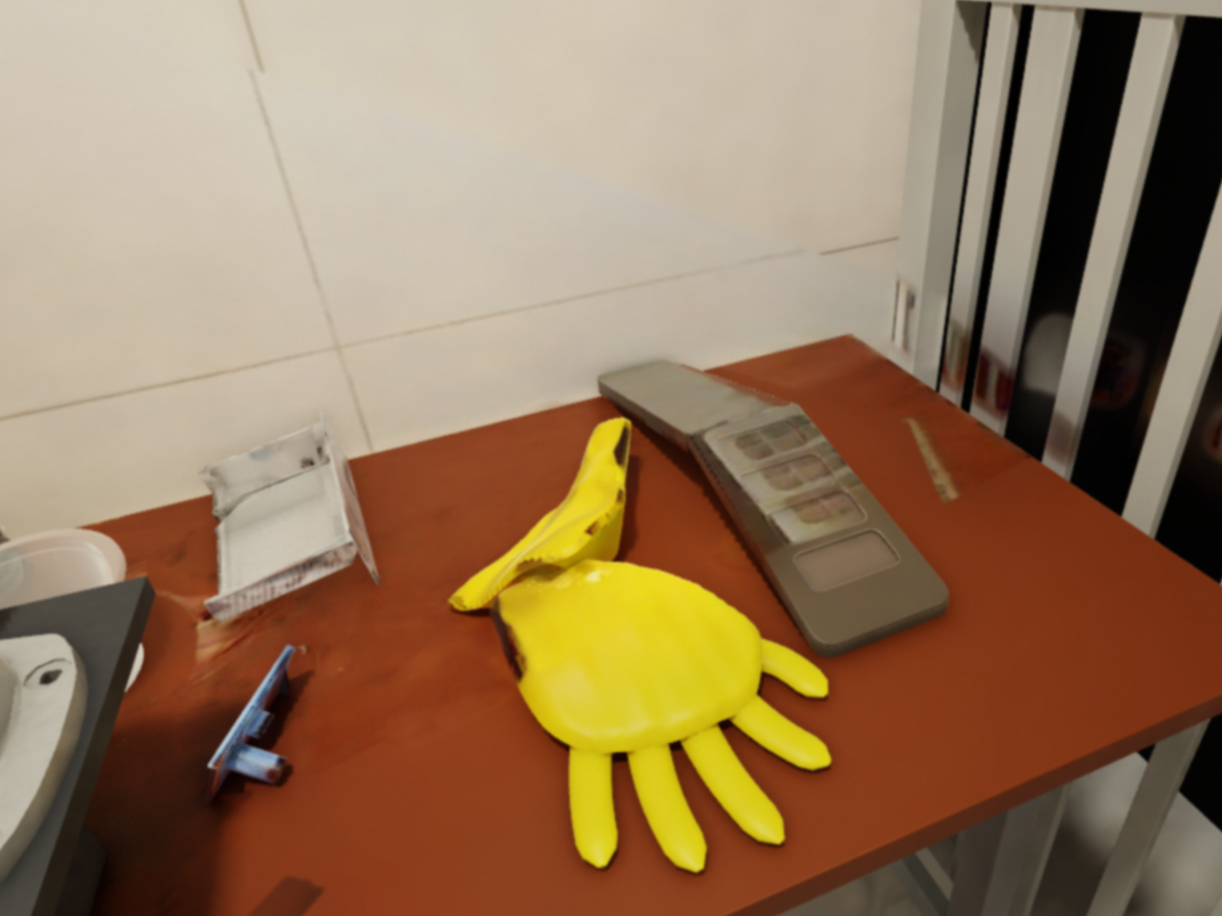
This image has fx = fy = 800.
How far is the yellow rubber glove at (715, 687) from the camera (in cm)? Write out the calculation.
Actual span ≈ 15.2 cm
Opposite edges: (568, 744), (801, 655)
Apparent span = √((801 - 568)² + (744 - 655)²) = 249 px
Depth = focal length × actual span / apparent span = 800 × 15.2 / 249 = 48.8 cm
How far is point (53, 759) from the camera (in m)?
0.303
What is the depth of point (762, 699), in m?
0.481
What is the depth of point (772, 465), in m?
0.608
